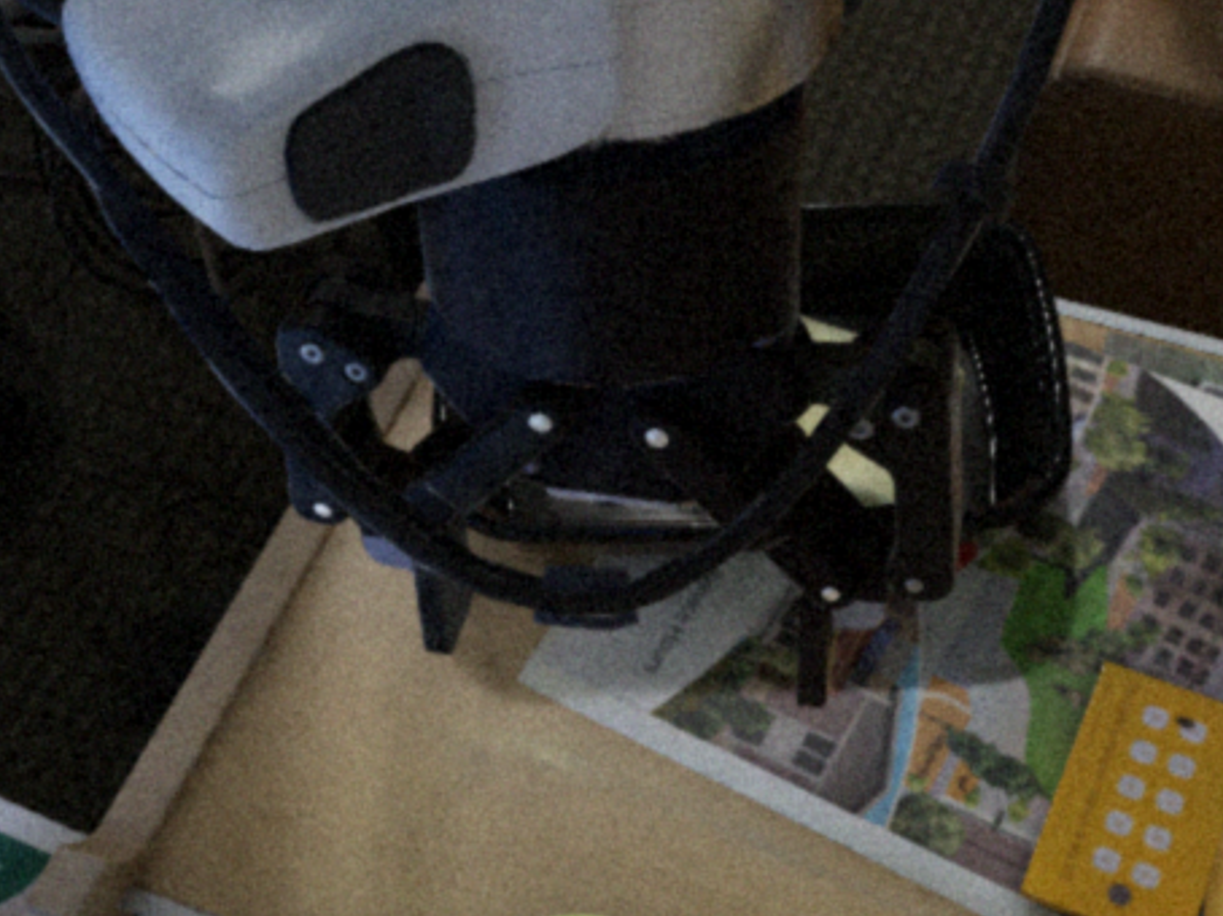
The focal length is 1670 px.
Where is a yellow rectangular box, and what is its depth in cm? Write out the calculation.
Location: (1127, 855)
Edges: (1061, 781), (1219, 838)
Size in the image = sqrt((1219 - 1061)^2 + (838 - 781)^2) = 168 px
Physical size ≈ 5.1 cm
Distance from the camera = focal length * physical size / size in the image = 1670 * 5.1 / 168 = 50.7 cm
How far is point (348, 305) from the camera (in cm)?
35.7
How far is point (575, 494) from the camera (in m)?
0.370
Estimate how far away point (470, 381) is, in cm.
35.3
